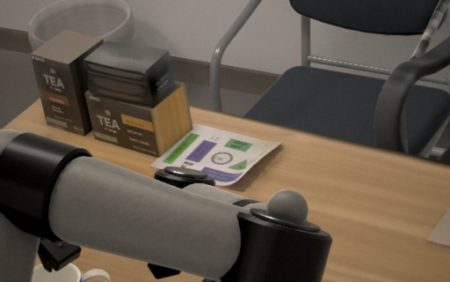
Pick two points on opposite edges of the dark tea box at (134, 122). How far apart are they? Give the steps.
Physical size ≈ 17.1 cm
Edges: (92, 127), (190, 116)
Size in pixels = √((190 − 92)² + (127 − 116)²) = 99 px
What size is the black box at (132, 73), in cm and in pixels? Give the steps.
Physical size ≈ 14.8 cm
Edges: (85, 67), (173, 80)
Size in pixels = √((173 − 85)² + (80 − 67)²) = 89 px
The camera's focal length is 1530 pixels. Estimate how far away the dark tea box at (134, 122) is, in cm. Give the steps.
Distance from the camera = focal length × physical size / size in pixels = 1530 × 17.1 / 99 = 264.3 cm
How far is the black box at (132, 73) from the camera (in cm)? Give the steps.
Distance from the camera = focal length × physical size / size in pixels = 1530 × 14.8 / 89 = 254.4 cm
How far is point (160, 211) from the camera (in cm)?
130.5
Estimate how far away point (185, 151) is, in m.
2.56
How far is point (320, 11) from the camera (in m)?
3.44
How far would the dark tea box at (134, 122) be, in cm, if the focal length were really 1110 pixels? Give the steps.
Distance from the camera = focal length × physical size / size in pixels = 1110 × 17.1 / 99 = 191.7 cm
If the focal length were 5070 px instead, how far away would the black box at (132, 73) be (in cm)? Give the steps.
Distance from the camera = focal length × physical size / size in pixels = 5070 × 14.8 / 89 = 843.1 cm
